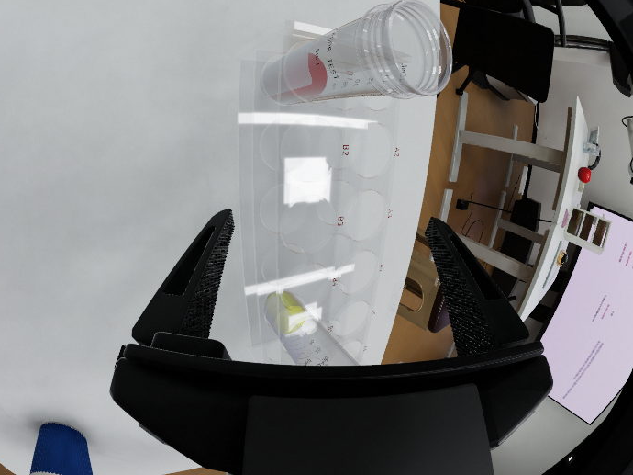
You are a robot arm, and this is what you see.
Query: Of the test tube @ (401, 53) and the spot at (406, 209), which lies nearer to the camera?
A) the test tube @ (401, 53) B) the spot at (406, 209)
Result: A
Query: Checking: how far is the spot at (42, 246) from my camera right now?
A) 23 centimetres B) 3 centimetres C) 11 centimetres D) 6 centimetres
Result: C
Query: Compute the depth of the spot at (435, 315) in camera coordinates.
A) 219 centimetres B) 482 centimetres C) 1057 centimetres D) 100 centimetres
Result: D
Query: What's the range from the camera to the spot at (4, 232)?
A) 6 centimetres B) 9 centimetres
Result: B
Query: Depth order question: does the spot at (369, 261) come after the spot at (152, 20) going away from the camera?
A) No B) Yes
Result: B
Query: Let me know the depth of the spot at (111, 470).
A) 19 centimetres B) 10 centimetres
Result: A
